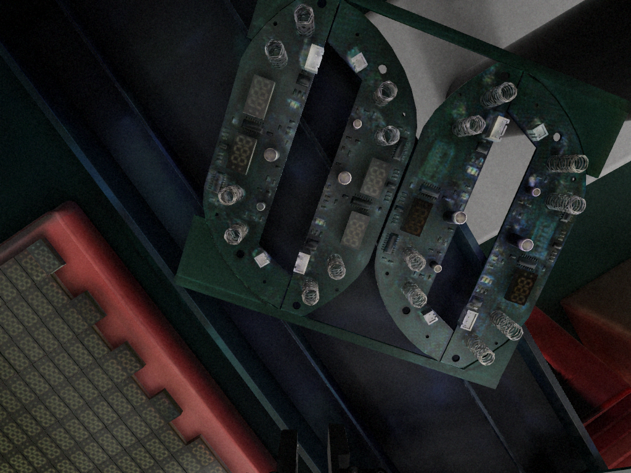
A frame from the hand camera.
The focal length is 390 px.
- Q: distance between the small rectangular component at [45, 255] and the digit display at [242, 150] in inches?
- 5.2 in.
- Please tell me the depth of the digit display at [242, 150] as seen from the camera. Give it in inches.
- 7.7 in.
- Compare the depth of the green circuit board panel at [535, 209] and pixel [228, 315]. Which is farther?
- Pixel [228, 315].
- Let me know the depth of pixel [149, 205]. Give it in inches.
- 9.4 in.
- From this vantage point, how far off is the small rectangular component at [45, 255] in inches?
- 8.7 in.
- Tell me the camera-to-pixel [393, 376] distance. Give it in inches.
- 10.4 in.
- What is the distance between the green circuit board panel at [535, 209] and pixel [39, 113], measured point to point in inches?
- 11.4 in.
